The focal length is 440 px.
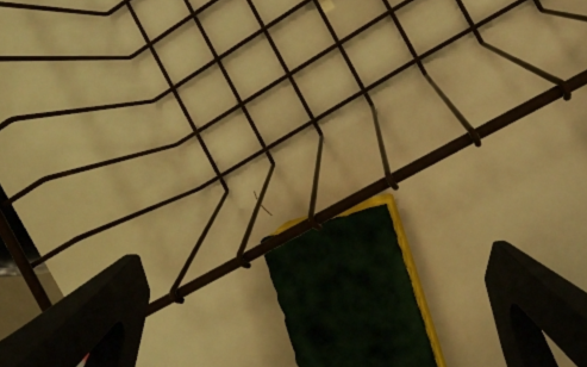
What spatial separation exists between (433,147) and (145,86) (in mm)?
168

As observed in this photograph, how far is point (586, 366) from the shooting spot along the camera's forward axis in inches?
2.80

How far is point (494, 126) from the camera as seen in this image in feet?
0.455

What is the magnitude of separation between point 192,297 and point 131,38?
0.508 ft

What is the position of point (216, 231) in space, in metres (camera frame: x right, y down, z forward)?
(-0.043, 0.027, 0.265)

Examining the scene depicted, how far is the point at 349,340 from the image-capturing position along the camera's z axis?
0.209m

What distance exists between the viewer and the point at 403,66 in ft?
0.709

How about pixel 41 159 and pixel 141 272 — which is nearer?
pixel 141 272

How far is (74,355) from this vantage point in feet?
0.279

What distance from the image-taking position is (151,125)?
0.874 feet

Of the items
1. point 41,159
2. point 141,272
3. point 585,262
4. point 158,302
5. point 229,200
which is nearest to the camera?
point 141,272

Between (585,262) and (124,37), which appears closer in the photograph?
(585,262)

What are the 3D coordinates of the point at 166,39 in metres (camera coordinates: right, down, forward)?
(-0.072, -0.082, 0.256)

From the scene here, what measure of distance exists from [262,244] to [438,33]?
0.138m

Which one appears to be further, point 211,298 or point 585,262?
point 211,298

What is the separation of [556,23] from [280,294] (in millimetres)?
187

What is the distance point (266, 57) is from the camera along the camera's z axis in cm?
24.1

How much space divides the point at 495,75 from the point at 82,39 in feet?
0.774

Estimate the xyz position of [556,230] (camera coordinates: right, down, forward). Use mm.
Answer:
(133, 24, 212)

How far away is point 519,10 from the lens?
20.1cm

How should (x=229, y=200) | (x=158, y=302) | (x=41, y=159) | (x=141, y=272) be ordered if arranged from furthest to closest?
1. (x=41, y=159)
2. (x=229, y=200)
3. (x=158, y=302)
4. (x=141, y=272)

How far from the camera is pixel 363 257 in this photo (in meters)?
0.201

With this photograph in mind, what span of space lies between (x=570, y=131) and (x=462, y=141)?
0.101m
